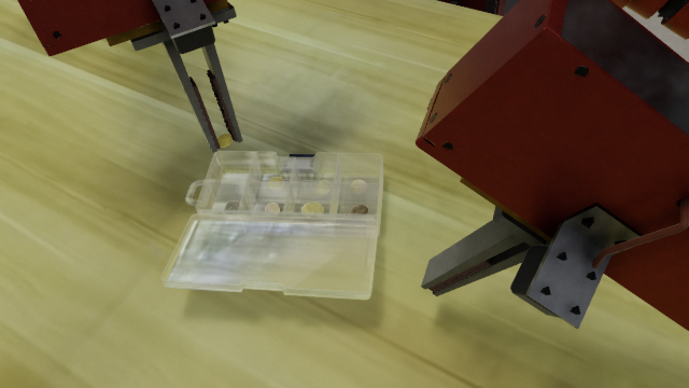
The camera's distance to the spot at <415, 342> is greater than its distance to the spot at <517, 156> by 6 in.
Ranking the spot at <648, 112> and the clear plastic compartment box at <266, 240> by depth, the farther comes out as the clear plastic compartment box at <266, 240>.
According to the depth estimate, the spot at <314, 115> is 20 in from the camera.
